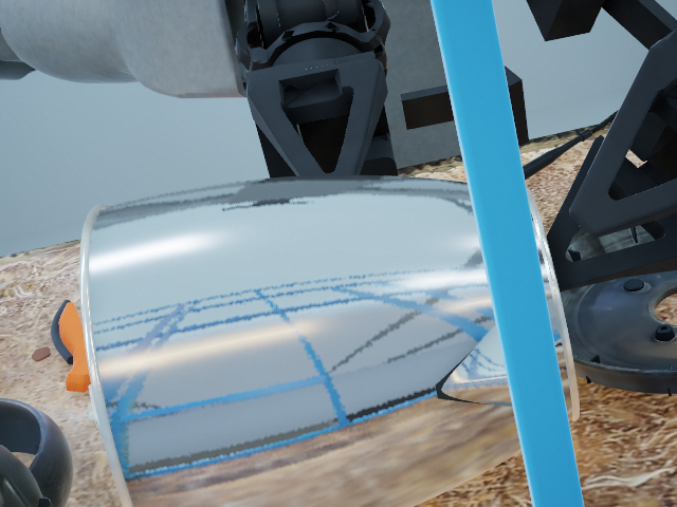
Tell me how far into the scene the black multimeter probe at (536, 163) sits, measured from the camera. Use cm. Number only. -> 93.2
Please report the distance between the lens and pixel (452, 355). Use cm. Number only. -> 59.6
Out of pixel (605, 301) and pixel (669, 133), which is closer in? -> pixel (669, 133)
Camera-to-pixel (120, 389) range? Use cm. Number only. -> 58.8
Tell me how far into the scene pixel (257, 357) sits, measured from the camera. Use cm. Number only. -> 58.6
depth from camera for pixel (180, 421)
Use cm. Number only. -> 58.7
Let me know the depth of pixel (592, 205). Use cm. Number only. -> 57.6
